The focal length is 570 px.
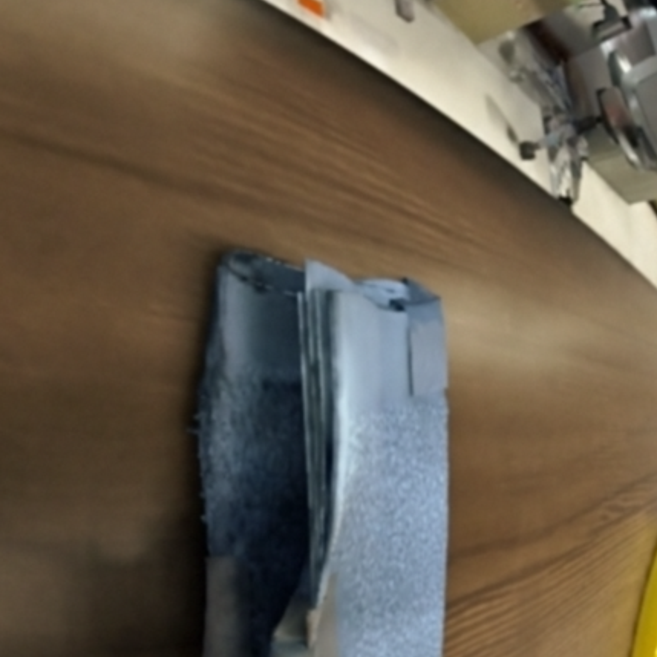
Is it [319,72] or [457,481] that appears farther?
[457,481]

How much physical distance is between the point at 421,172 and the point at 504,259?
5.7cm

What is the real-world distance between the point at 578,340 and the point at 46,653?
25.8cm

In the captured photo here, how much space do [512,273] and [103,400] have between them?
171mm

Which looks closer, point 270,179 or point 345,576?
point 345,576

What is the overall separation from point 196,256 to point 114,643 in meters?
0.083

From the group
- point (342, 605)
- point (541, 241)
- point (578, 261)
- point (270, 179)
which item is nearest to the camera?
point (342, 605)

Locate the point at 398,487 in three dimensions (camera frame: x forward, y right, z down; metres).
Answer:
(0.139, 0.018, 0.040)

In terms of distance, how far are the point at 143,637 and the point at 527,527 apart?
0.165 meters

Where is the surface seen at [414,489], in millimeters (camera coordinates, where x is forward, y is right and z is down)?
(145, 23, 42)

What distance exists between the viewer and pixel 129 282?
10.9 cm

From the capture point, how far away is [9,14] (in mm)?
92

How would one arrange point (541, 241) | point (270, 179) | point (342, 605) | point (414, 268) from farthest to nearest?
point (541, 241), point (414, 268), point (270, 179), point (342, 605)

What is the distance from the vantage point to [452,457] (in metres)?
0.180

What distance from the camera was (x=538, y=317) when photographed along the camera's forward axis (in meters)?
0.235

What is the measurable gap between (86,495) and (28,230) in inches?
2.00

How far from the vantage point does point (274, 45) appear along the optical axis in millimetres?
144

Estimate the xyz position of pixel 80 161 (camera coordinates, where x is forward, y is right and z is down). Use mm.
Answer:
(103, -49, -33)

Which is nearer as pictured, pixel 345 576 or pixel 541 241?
pixel 345 576

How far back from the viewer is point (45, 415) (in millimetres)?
94

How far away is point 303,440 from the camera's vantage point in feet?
0.416

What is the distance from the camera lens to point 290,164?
0.468 ft

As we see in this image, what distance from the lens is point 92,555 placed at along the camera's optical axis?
97mm
